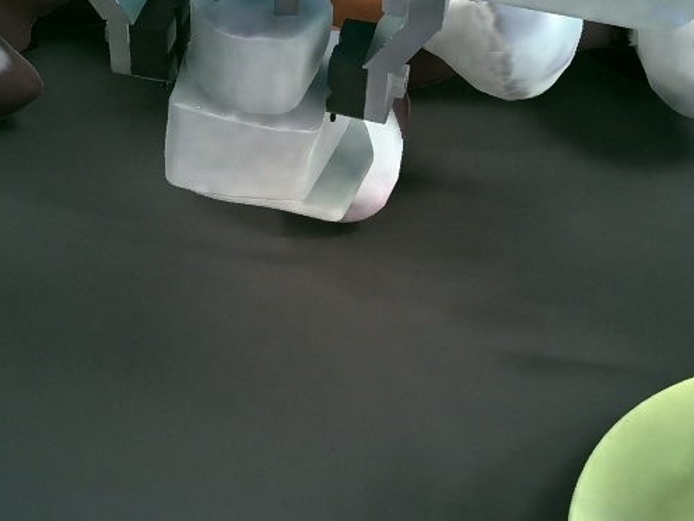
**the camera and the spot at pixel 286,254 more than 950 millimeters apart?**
no

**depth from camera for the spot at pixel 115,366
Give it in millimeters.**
around 438 millimeters

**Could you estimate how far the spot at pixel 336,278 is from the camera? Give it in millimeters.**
around 484 millimeters

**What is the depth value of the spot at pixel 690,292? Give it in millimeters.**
around 497 millimeters

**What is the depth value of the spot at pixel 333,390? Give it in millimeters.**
around 439 millimeters

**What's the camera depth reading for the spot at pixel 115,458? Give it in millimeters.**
around 407 millimeters

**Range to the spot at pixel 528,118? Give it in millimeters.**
around 581 millimeters

